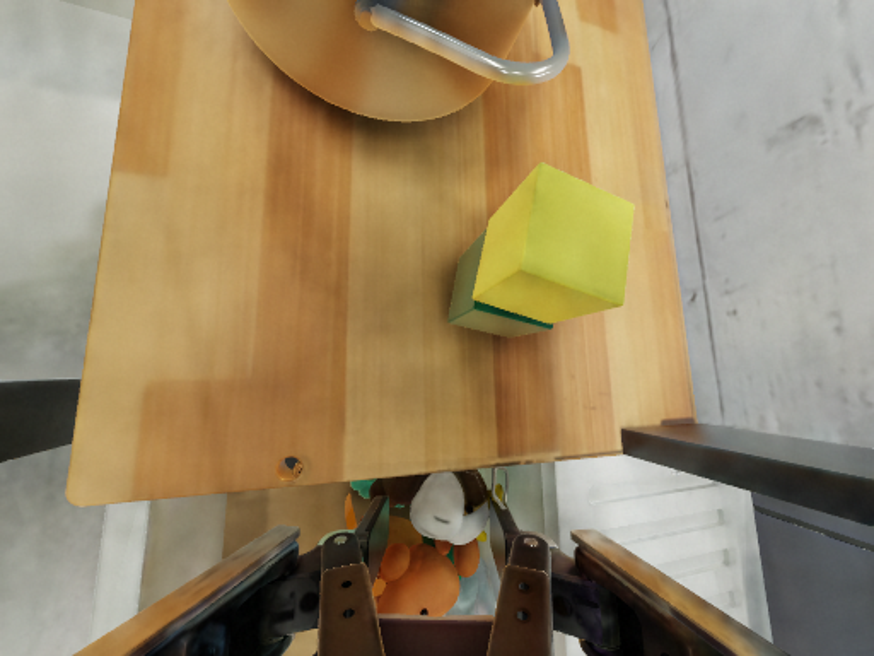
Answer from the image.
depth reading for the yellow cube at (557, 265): 6.8 cm.
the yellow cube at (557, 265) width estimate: 4.0 cm.
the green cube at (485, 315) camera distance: 9.8 cm.
